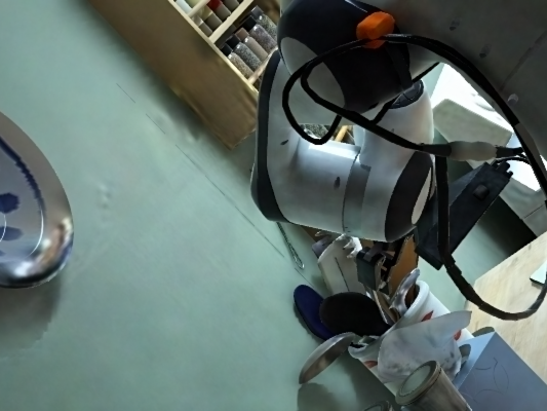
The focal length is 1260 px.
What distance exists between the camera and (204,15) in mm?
1913

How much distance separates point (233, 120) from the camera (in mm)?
1840

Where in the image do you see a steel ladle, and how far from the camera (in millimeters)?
[318,355], 1610 millimeters

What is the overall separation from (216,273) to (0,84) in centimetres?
36.7

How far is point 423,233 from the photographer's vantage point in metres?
1.41

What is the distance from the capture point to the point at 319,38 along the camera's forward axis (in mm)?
904

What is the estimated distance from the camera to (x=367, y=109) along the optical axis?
0.94 metres

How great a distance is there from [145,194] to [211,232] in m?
0.12

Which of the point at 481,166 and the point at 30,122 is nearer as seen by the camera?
the point at 481,166

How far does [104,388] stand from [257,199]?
270 mm

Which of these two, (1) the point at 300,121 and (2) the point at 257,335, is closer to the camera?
(1) the point at 300,121

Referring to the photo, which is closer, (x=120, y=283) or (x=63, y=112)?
(x=120, y=283)

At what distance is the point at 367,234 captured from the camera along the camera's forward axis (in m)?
1.31

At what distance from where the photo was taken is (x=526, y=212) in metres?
2.33

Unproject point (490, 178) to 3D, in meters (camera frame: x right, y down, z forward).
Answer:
(0.248, -0.031, 1.445)

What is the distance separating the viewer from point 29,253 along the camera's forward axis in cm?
136.1

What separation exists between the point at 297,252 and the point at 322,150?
53.7cm

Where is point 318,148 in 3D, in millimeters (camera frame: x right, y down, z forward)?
(47, -59, 1316)
